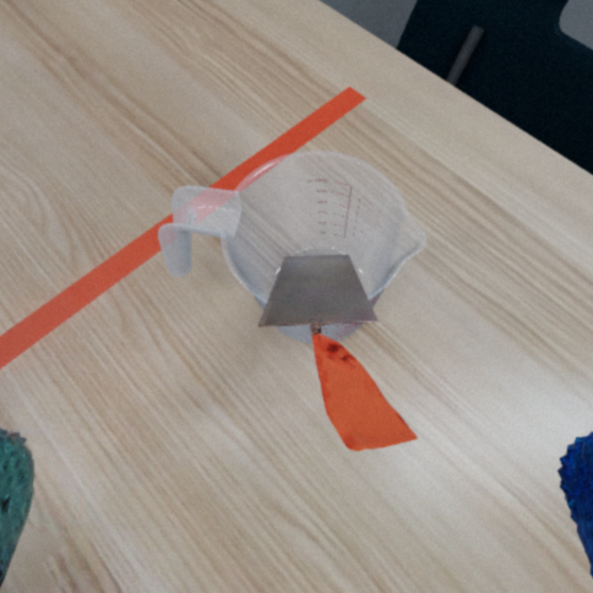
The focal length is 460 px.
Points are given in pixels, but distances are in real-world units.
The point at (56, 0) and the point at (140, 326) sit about 36.4 centimetres from each other.
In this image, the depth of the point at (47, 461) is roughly 27.9 centimetres.
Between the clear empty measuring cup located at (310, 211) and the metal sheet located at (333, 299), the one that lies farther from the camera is the clear empty measuring cup.
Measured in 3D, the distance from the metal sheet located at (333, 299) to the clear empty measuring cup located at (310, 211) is 10.1 centimetres.
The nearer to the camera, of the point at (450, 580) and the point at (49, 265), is the point at (450, 580).
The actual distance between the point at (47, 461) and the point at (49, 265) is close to 12.9 centimetres.
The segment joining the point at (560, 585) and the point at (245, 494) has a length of 16.7 centimetres.
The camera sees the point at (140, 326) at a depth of 30.7 centimetres.
